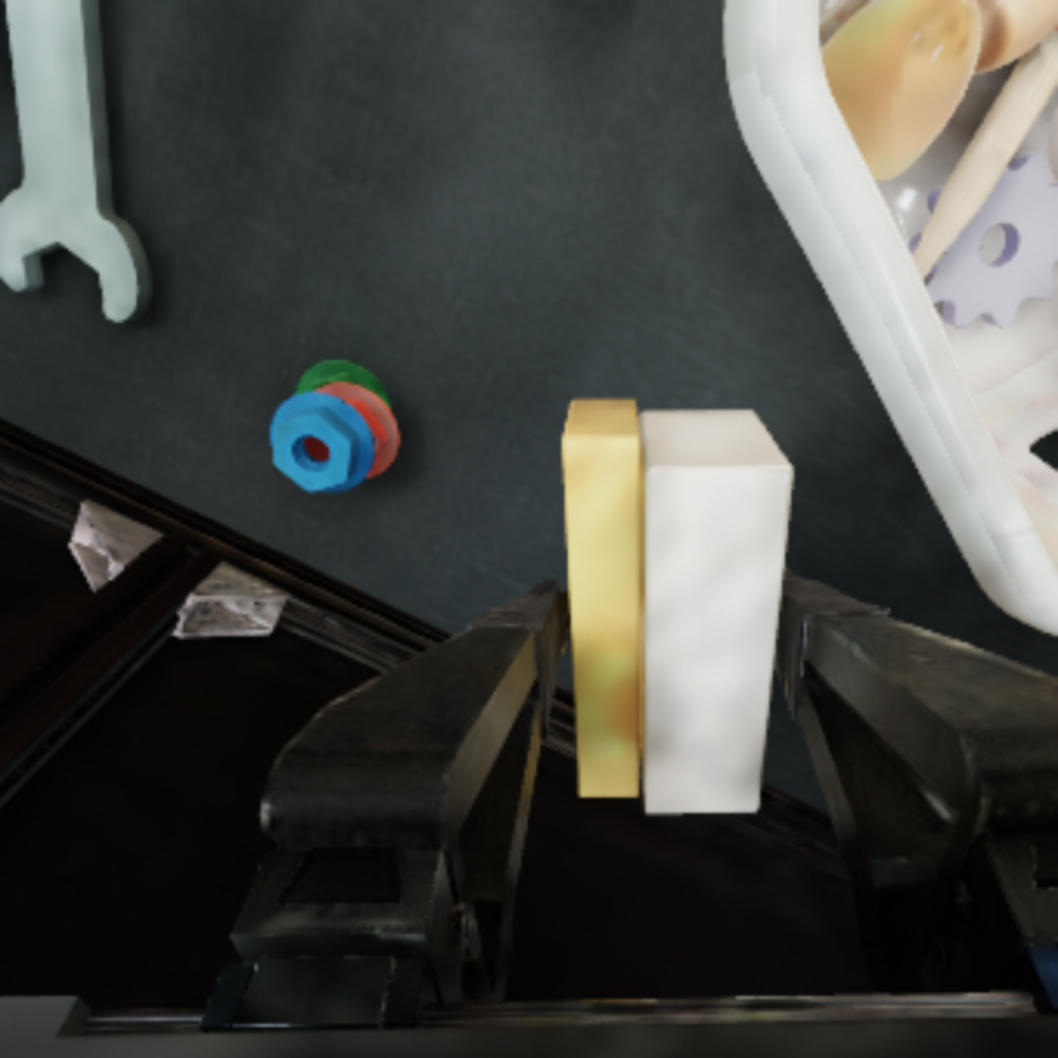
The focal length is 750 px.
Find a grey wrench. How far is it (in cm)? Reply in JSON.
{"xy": [38, 212], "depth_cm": 23.5}
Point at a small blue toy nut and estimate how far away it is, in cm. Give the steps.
Position in the image: (342, 463)
Edges: (288, 475), (355, 409)
Size in the image = sqrt((355 - 288)**2 + (475 - 409)**2) = 94 px
Physical size ~ 3.1 cm
Distance from the camera = focal length * physical size / size in the image = 750 * 3.1 / 94 = 24.7 cm
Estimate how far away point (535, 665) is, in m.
0.127
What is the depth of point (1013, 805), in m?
0.079
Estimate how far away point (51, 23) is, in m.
0.213
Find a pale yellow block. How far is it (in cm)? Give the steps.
Position in the image: (603, 634)
Edges: (600, 401), (600, 797)
Size in the image = 797 - 401 = 396 px
Physical size ~ 7.5 cm
Distance from the camera = focal length * physical size / size in the image = 750 * 7.5 / 396 = 14.2 cm
